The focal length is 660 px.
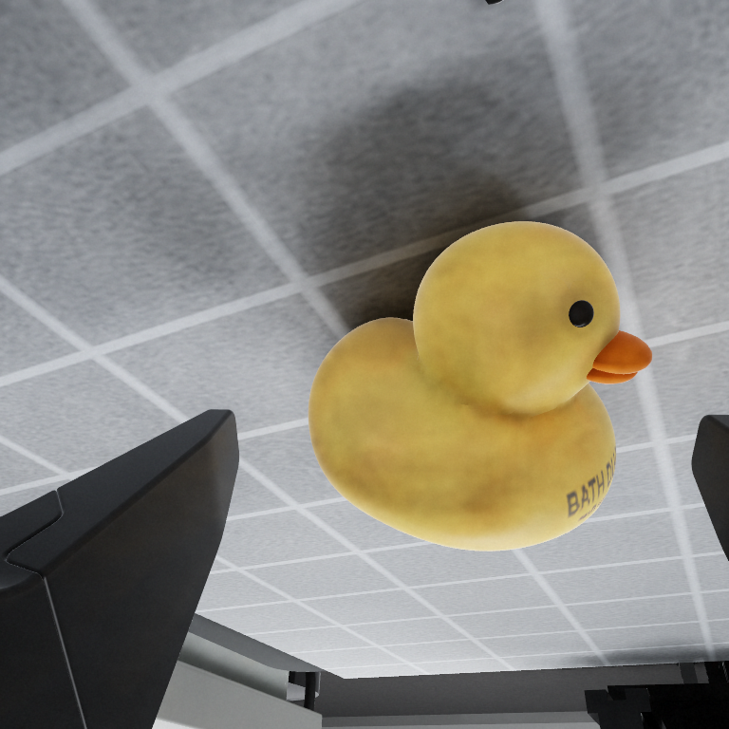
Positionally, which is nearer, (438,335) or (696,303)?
(438,335)

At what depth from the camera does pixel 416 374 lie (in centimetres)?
9.6

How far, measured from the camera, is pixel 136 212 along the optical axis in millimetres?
98

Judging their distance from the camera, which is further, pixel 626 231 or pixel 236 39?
pixel 626 231

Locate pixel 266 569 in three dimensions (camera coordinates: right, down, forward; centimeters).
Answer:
(-3.4, 7.1, 22.7)

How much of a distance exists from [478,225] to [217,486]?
5.5cm

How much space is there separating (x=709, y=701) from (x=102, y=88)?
0.53m

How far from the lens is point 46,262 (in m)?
0.11

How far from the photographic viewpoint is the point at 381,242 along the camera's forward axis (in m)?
0.10

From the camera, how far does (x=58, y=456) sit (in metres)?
0.16

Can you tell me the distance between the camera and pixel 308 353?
0.410 feet

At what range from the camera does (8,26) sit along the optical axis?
0.08 meters

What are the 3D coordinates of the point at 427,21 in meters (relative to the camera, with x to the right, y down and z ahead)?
(0.007, -0.039, 0.074)

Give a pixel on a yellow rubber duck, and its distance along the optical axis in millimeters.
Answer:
(435, 460), 84 millimeters

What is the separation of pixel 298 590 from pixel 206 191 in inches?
7.36

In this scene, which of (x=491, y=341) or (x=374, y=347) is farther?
(x=374, y=347)

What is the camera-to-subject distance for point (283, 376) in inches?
5.18

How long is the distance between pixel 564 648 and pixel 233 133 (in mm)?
291
